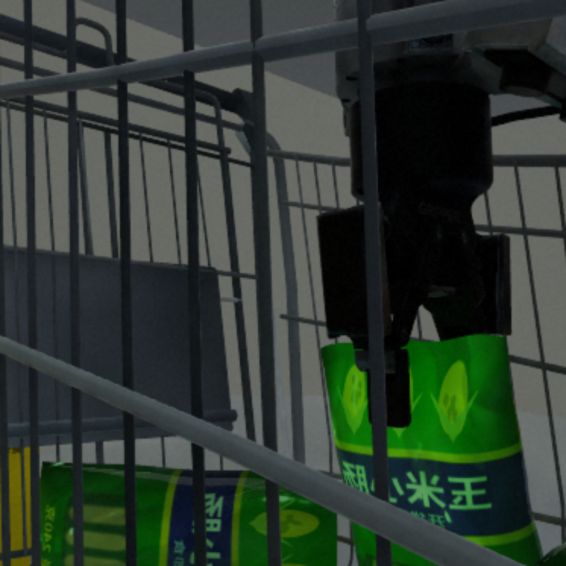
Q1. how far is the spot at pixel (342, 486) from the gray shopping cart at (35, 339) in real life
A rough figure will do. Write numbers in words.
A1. Fourteen centimetres

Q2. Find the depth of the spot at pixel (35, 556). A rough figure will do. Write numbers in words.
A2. Twenty-one centimetres

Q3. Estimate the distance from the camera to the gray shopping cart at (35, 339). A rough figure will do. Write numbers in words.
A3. Twenty-two centimetres

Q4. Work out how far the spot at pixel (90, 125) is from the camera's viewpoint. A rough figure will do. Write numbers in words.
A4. Sixty-five centimetres

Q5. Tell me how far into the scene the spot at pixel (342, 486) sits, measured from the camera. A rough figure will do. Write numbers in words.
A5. Twelve centimetres

